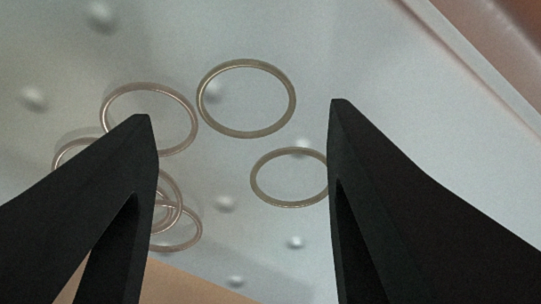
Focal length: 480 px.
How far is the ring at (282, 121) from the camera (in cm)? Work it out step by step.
Actual size ≈ 2.0 cm
Edge pixels: (195, 98), (296, 98)
Size in the image = 296 - 195 = 101 px
Distance = focal length · actual size / size in the image = 480 · 2.0 / 101 = 9.5 cm
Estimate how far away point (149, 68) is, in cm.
9.2
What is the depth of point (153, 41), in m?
0.089
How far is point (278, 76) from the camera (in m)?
0.091
